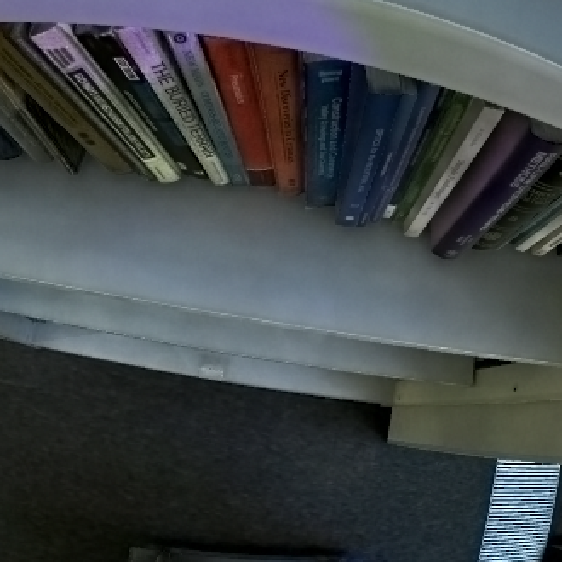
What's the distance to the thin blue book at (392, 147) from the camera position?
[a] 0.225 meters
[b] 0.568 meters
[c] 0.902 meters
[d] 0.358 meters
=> d
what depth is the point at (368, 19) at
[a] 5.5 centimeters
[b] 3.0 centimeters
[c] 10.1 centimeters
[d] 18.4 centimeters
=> c
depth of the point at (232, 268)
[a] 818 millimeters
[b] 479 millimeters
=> b
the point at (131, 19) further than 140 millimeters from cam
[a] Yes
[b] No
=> b
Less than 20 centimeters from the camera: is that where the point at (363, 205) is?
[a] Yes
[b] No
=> b
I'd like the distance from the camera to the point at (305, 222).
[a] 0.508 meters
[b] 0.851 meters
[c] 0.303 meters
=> a
